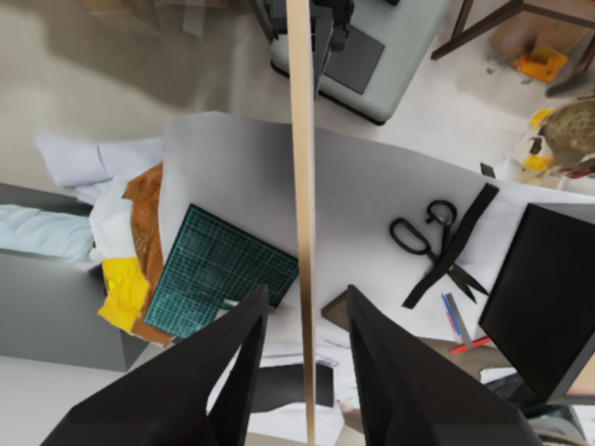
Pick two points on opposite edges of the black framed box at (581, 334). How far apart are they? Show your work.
Real size ~ 29.5 cm
Endpoints: (580, 405), (583, 203)
Apparent size = sqrt((583 - 580)**2 + (405 - 203)**2) = 202 px
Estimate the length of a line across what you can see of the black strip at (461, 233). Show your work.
Real size ~ 26.3 cm
Endpoints: (410, 309), (495, 186)
Apparent size = sqrt((495 - 410)**2 + (309 - 186)**2) = 150 px
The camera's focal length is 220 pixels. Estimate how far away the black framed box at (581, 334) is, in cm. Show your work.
Depth = focal length * real size / apparent size = 220 * 29.5 / 202 = 32.1 cm
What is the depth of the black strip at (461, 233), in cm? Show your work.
Depth = focal length * real size / apparent size = 220 * 26.3 / 150 = 38.6 cm
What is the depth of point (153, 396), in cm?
4.5
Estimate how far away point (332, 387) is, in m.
0.463
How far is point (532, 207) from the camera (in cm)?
35.8
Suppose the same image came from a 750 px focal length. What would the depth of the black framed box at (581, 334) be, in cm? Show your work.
Depth = focal length * real size / apparent size = 750 * 29.5 / 202 = 109.5 cm
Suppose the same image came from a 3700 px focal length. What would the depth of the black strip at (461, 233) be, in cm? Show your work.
Depth = focal length * real size / apparent size = 3700 * 26.3 / 150 = 648.7 cm
